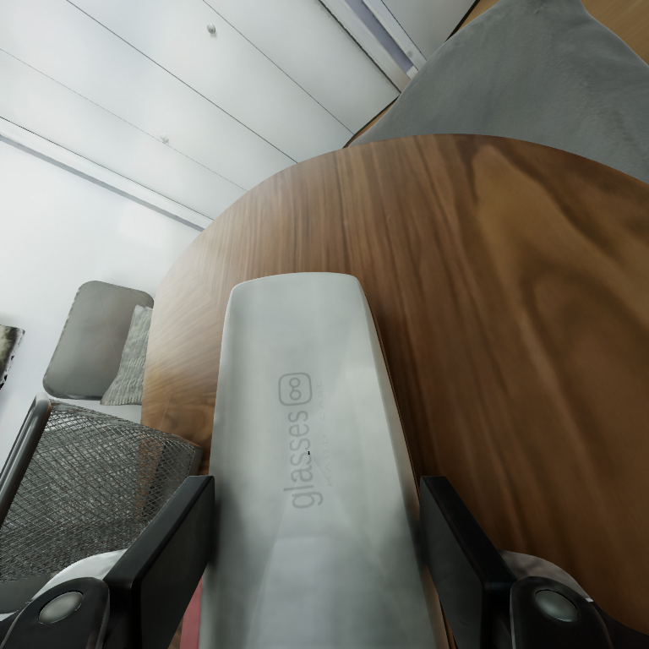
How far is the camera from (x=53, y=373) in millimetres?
1493

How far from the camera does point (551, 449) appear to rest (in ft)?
0.319

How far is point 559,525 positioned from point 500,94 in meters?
0.956

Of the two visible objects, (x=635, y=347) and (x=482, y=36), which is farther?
(x=482, y=36)

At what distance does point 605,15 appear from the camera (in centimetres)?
112.1

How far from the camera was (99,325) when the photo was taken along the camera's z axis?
168.2 centimetres

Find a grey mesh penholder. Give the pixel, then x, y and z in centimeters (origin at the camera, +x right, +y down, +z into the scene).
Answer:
[187, 459], at (-11.1, 10.9, 26.8)

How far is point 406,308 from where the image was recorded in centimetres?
15.7

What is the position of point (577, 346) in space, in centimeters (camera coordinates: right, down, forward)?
(7.7, 0.7, 10.1)

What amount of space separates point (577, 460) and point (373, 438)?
0.056 metres

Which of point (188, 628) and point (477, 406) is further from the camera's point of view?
point (188, 628)

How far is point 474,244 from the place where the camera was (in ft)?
0.462

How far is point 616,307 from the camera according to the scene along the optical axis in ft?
0.320

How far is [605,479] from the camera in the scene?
87 mm

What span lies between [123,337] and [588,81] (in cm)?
198.2

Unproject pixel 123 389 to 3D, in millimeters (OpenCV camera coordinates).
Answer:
(-872, 281, 1439)

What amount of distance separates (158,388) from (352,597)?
38.0 centimetres
